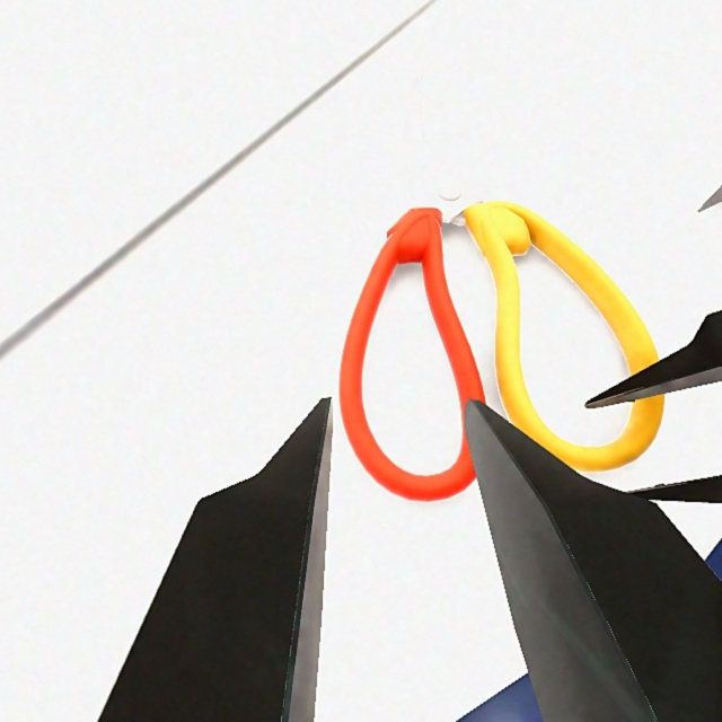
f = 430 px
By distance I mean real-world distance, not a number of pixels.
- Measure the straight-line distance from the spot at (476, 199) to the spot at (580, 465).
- Approx. 9.8 centimeters
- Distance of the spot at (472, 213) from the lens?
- Approx. 15.4 centimeters
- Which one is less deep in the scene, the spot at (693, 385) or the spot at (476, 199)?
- The spot at (693, 385)
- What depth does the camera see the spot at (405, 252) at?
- Approx. 14.8 centimeters
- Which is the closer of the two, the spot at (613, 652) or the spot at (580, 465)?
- The spot at (613, 652)
